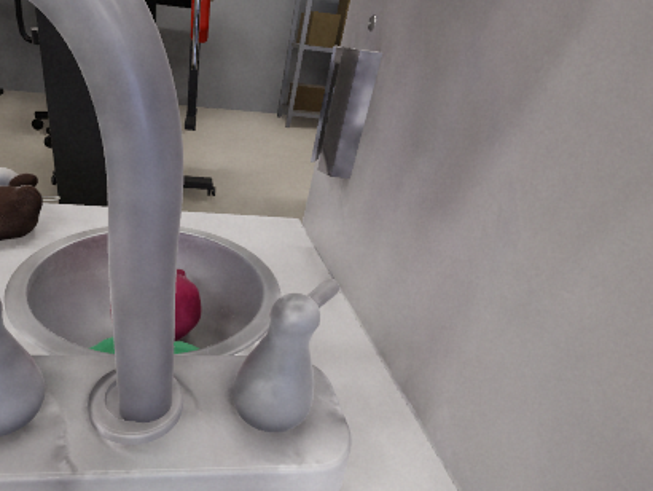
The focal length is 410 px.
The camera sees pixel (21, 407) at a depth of 10.7 cm.
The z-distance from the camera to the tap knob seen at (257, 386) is 13.5 cm.
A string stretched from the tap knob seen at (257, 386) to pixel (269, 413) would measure 1.0 cm.
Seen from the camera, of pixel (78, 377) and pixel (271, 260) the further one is pixel (271, 260).
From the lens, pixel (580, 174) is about 14.0 cm away.
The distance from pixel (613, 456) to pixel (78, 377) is 16.7 cm.
